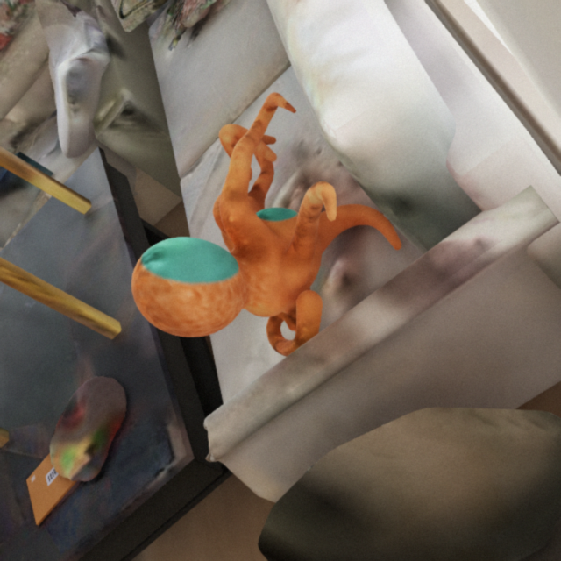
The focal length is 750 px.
Measured in 3D, the distance from the spot at [124, 479] to the spot at [7, 309] is 0.9 meters.
Measured in 3D, the distance from the flat orange-brown rectangle at [50, 491] to the spot at [184, 23] is 1.4 meters.
Measured in 3D, the distance from the spot at [116, 289] to the spot at [8, 521] is 0.6 meters.
Measured in 3D, the distance from the spot at [482, 511] to the spot at [534, 515] is 0.1 meters.
The flat orange-brown rectangle at [50, 491] appears at a camera distance of 1.6 meters.
Looking at the spot at [482, 511] and the spot at [116, 289], the camera sits closer to the spot at [482, 511].
